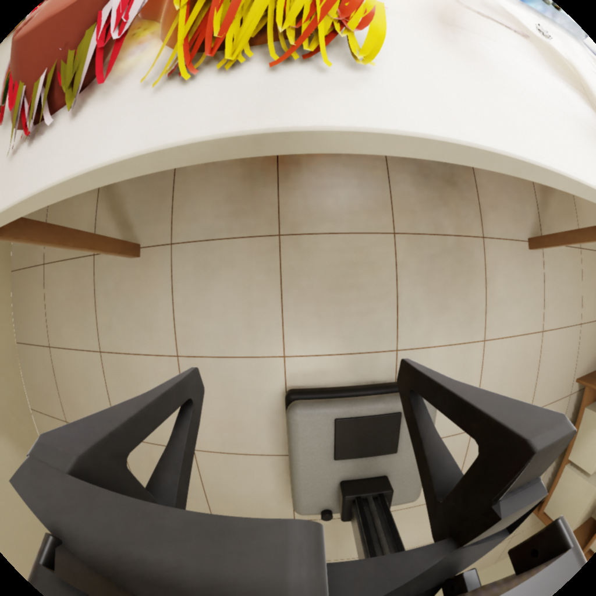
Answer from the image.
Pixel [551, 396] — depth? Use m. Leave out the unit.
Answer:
0.883
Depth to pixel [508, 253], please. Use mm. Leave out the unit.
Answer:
856
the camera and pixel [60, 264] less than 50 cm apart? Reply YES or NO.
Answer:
NO
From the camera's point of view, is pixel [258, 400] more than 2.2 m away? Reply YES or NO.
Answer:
NO
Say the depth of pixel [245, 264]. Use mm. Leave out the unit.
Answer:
874
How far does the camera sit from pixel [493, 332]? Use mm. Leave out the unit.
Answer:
872
